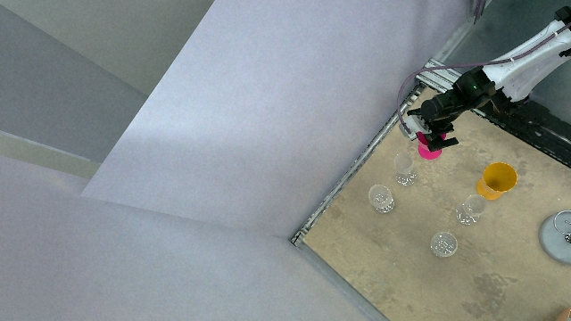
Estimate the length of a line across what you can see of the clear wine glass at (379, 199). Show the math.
Actual size ≈ 6.7 cm
Opposite edges: (373, 206), (389, 190)
Size in pixels = √((389 − 373)² + (206 − 190)²) = 23 px
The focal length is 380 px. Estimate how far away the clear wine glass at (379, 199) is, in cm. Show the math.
Distance from the camera = focal length × actual size / size in pixels = 380 × 6.7 / 23 = 110.7 cm
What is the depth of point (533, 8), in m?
1.278
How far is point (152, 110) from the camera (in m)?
0.547
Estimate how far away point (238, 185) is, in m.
0.862
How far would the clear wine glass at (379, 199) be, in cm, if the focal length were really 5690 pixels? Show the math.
Distance from the camera = focal length × actual size / size in pixels = 5690 × 6.7 / 23 = 1657.5 cm
